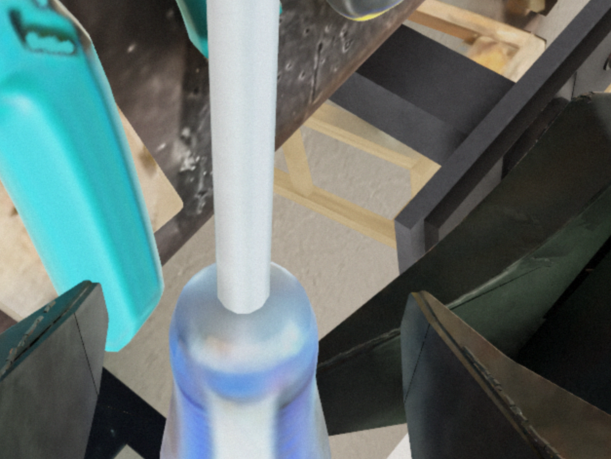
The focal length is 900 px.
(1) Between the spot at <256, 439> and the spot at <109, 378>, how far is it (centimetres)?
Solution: 116.0 centimetres
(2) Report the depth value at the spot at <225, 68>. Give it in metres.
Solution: 0.093 metres
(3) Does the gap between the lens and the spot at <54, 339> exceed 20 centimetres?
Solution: no
